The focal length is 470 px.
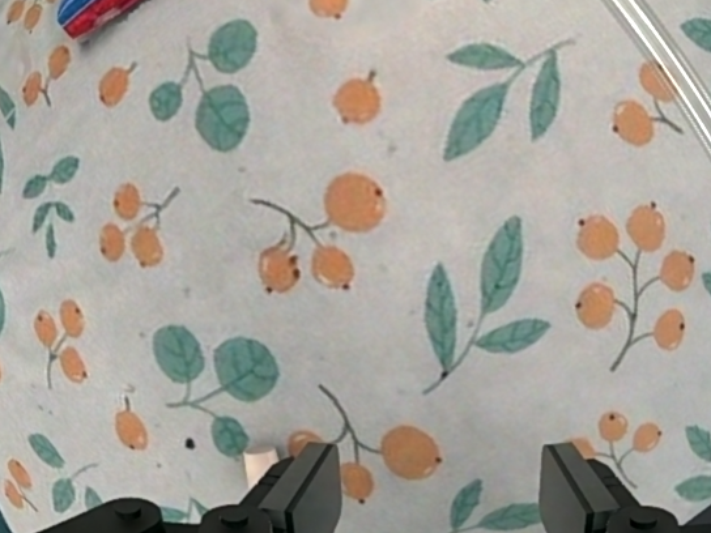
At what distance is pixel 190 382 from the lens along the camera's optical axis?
0.239 metres

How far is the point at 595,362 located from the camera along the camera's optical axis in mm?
201

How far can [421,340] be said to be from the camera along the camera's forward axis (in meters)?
0.215

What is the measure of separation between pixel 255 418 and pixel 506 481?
0.128m

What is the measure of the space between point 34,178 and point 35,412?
0.152 m

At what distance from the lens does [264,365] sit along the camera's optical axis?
231 millimetres

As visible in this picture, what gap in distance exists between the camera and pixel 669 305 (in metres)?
0.194

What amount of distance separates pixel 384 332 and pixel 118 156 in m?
0.176

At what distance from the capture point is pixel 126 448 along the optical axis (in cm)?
25.0

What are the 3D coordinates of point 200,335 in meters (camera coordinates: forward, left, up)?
(0.238, 0.081, -0.037)

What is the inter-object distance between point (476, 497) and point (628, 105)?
21.0 centimetres

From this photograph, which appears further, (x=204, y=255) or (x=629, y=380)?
(x=204, y=255)

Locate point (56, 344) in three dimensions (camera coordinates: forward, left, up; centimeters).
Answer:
(25.9, 18.9, -5.5)

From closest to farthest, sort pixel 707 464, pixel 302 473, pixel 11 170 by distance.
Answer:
pixel 302 473
pixel 707 464
pixel 11 170

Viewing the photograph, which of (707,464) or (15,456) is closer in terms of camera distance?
(707,464)

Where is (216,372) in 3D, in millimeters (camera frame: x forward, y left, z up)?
(237, 73, -56)

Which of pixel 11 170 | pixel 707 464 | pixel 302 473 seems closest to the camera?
pixel 302 473

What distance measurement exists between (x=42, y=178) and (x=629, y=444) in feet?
1.203

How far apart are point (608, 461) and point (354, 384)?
0.435 feet

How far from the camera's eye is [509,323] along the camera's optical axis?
0.209 meters

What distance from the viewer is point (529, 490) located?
20.9cm

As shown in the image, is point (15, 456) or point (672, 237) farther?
point (15, 456)

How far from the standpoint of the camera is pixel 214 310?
23.5cm
